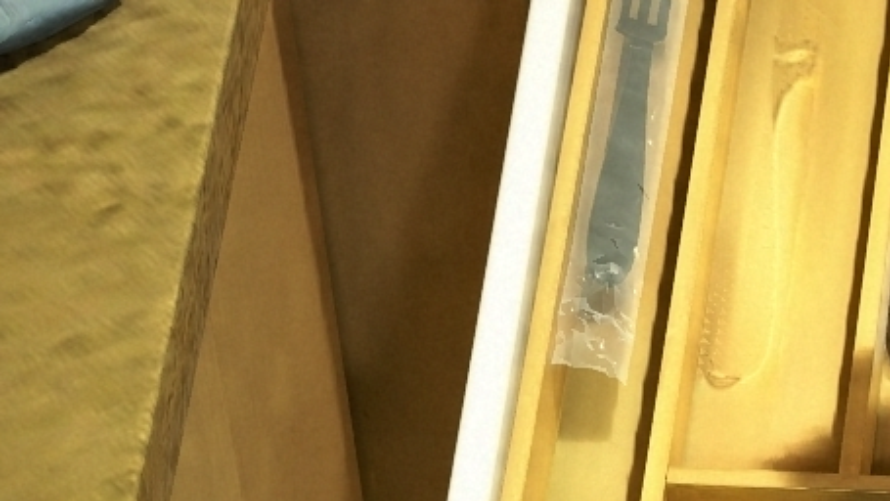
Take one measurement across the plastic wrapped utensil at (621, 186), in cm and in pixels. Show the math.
Actual span ≈ 2.4 cm
Endpoints: (583, 180), (657, 192)
Span in pixels = sqrt((657 - 583)^2 + (192 - 180)^2) = 75 px
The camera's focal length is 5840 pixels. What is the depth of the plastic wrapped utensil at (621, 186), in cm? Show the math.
Depth = focal length * actual span / span in pixels = 5840 * 2.4 / 75 = 186.9 cm
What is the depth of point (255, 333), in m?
2.008
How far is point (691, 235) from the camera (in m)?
1.828
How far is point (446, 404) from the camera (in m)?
2.213
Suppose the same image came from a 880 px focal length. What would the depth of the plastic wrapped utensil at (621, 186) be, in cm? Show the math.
Depth = focal length * actual span / span in pixels = 880 * 2.4 / 75 = 28.2 cm
